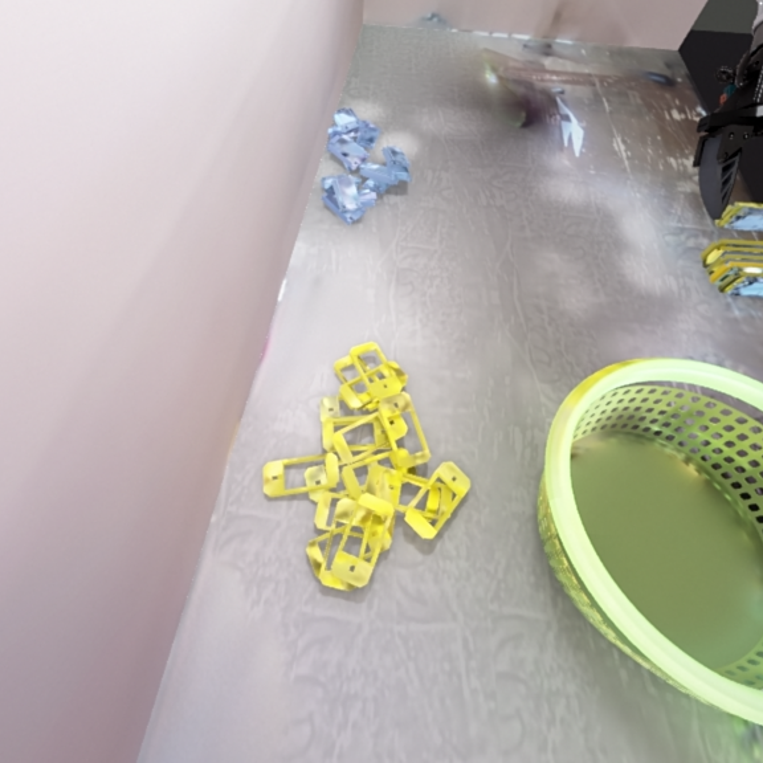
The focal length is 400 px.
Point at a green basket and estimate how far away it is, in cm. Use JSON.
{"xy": [701, 550], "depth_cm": 32.3}
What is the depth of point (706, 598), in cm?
30.6
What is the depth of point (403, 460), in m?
0.334
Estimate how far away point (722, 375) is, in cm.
31.6
